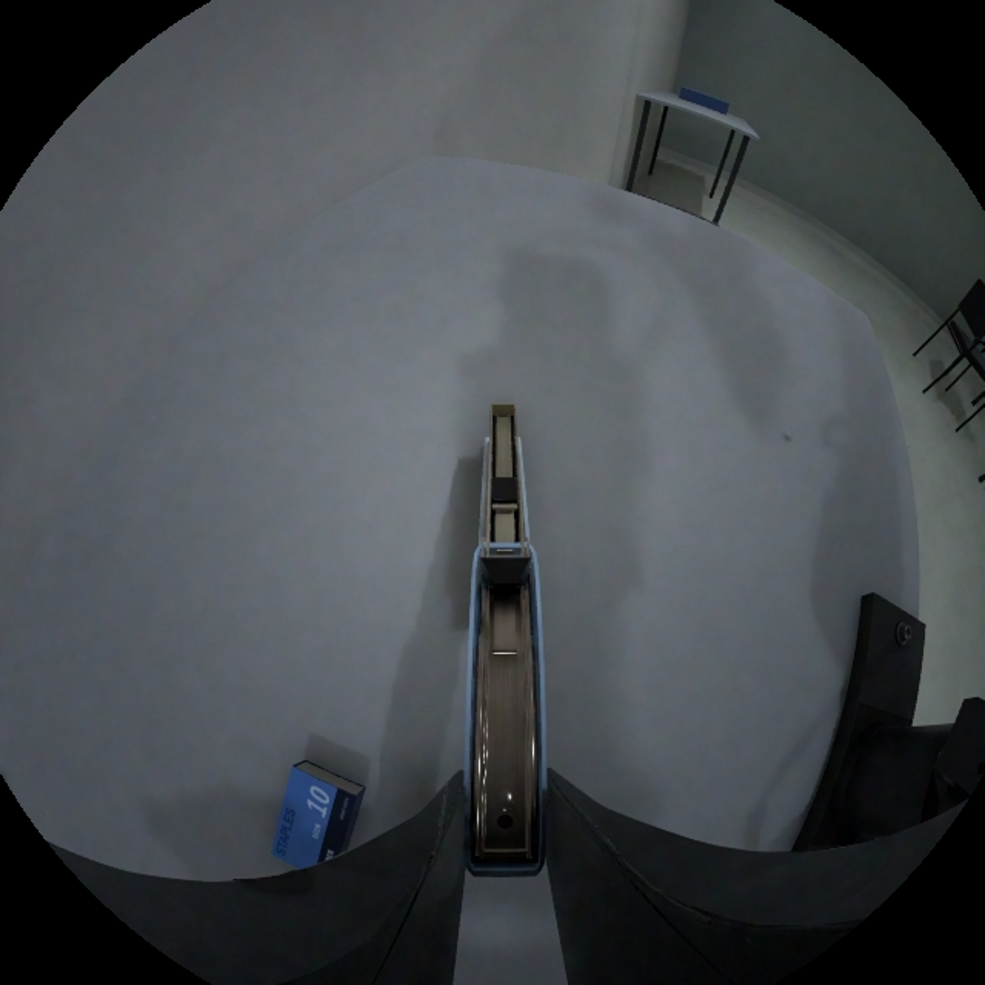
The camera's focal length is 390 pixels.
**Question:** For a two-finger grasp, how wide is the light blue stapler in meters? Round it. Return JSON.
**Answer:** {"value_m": 0.02}

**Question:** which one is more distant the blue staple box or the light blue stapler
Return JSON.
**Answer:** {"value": "blue staple box"}

